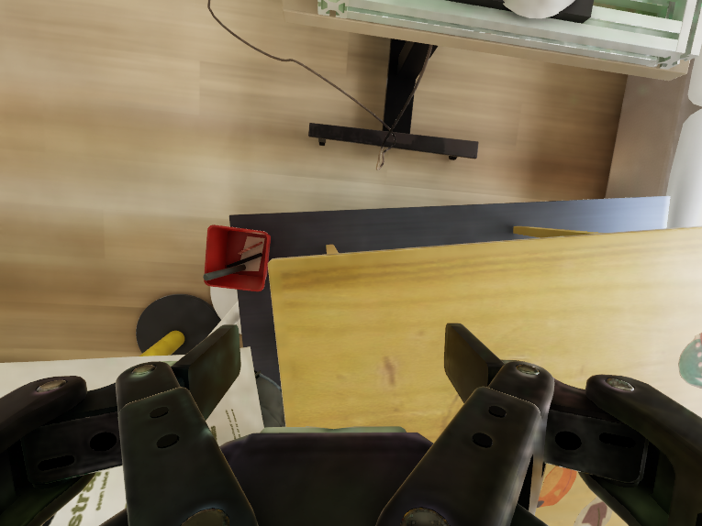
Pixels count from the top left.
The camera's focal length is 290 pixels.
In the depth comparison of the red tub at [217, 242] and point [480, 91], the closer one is the red tub at [217, 242].
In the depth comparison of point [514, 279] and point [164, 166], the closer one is point [514, 279].
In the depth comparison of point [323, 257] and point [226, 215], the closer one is point [323, 257].
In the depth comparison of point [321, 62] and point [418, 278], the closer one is point [418, 278].
